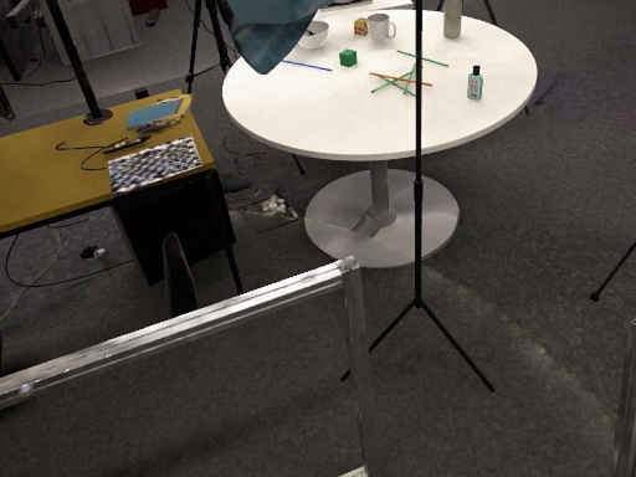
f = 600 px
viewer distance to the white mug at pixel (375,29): 244 cm.
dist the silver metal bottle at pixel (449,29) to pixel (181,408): 179 cm.
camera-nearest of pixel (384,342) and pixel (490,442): Pixel (490,442).
